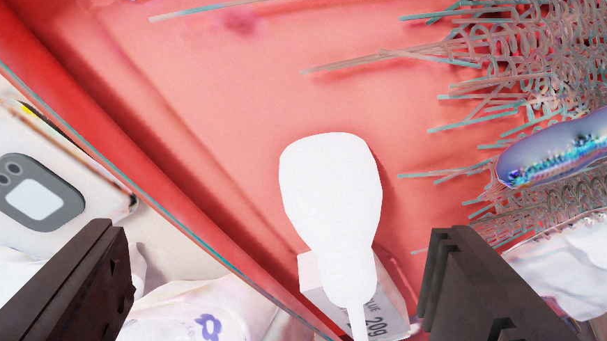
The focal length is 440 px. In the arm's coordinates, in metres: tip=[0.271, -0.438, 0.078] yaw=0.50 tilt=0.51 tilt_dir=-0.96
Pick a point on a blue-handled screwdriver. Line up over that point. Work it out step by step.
Blue-handled screwdriver: pixel (584, 137)
Where the gripper would land: (265, 12)
Error right in the picture ≈ 0.117 m
Error up in the picture ≈ -0.028 m
Picture right, in the arm's axes = (cos(yaw), sin(yaw)) = (cos(0.50), sin(0.50)) = (0.878, 0.479)
Picture up, in the arm's axes = (-sin(yaw), cos(yaw)) = (-0.479, 0.878)
Move = error right × picture right + error up × picture up = 0.117 × (0.878, 0.479) + (-0.028) × (-0.479, 0.878) = (0.116, 0.031) m
Target = tip + move = (0.271, -0.438) + (0.116, 0.031) = (0.387, -0.407) m
Length of the move = √(0.116² + 0.031²) = 0.120 m
Lined up to begin with (within 0.02 m)? 0.120 ≥ 0.02, so no
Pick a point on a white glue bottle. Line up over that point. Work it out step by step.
White glue bottle: pixel (312, 168)
Where the gripper would land: (265, 12)
Error right in the picture ≈ 0.016 m
Error up in the picture ≈ -0.051 m
Picture right, in the arm's axes = (cos(yaw), sin(yaw)) = (cos(0.50), sin(0.50)) = (0.878, 0.479)
Picture up, in the arm's axes = (-sin(yaw), cos(yaw)) = (-0.479, 0.878)
Move = error right × picture right + error up × picture up = 0.016 × (0.878, 0.479) + (-0.051) × (-0.479, 0.878) = (0.038, -0.037) m
Target = tip + move = (0.271, -0.438) + (0.038, -0.037) = (0.309, -0.475) m
Length of the move = √(0.038² + (-0.037)²) = 0.053 m
Lined up to begin with (within 0.02 m)? 0.053 ≥ 0.02, so no
